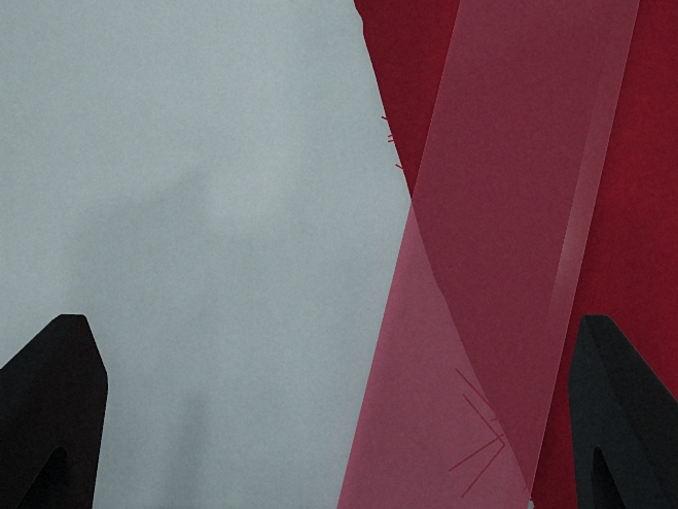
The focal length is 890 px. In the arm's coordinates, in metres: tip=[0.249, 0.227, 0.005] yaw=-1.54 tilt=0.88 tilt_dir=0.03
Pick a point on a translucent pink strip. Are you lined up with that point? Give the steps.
Translucent pink strip: pixel (502, 73)
Going straight down, the gripper lands at: (360, 335)
Error right in the picture ~ 0.028 m
Error up in the picture ~ 0.050 m
Picture right, in the arm's axes = (cos(yaw), sin(yaw)) = (cos(-1.54), sin(-1.54)) = (0.031, -1.000)
Picture up, in the arm's axes = (-sin(yaw), cos(yaw)) = (1.000, 0.031)
Move = error right * picture right + error up * picture up = 0.028 * (0.031, -1.000) + 0.050 * (1.000, 0.031) = (0.051, -0.026) m
New position = tip + move = (0.249, 0.227) + (0.051, -0.026) = (0.300, 0.201) m
Length of the move = sqrt(0.051**2 + (-0.026)**2) = 0.057 m
Lined up (within 0.02 m)? 0.057 >= 0.02, so no
